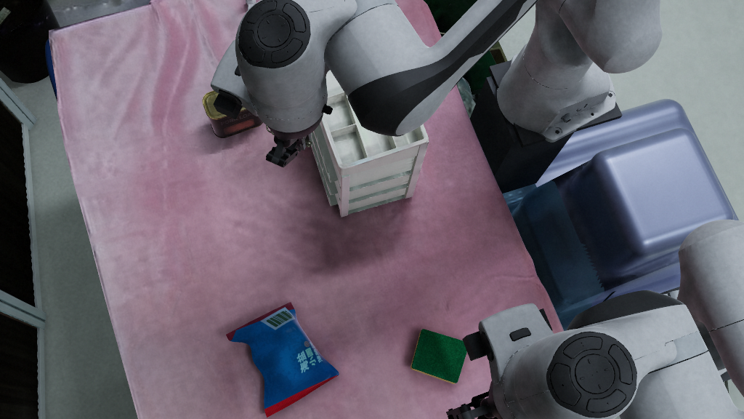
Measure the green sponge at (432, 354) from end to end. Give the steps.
Actual span ~ 8.2 cm
Opposite edges: (415, 349), (463, 364)
Apparent span = sqrt((463 - 415)**2 + (364 - 349)**2) = 50 px
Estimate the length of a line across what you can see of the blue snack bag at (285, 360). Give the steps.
Actual span ~ 14.7 cm
Opposite edges: (263, 315), (303, 397)
Apparent span = sqrt((303 - 263)**2 + (397 - 315)**2) = 91 px
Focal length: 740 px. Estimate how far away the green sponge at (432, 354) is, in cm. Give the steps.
Depth = focal length * actual span / apparent span = 740 * 8.2 / 50 = 121.4 cm
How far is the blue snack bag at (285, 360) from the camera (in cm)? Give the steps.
Depth = focal length * actual span / apparent span = 740 * 14.7 / 91 = 119.5 cm
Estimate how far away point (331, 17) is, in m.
0.714
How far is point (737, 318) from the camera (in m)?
0.898
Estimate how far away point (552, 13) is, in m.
1.123
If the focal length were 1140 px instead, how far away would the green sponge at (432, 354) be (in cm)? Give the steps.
Depth = focal length * actual span / apparent span = 1140 * 8.2 / 50 = 187.0 cm
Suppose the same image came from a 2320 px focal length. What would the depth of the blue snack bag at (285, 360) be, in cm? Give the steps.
Depth = focal length * actual span / apparent span = 2320 * 14.7 / 91 = 374.8 cm
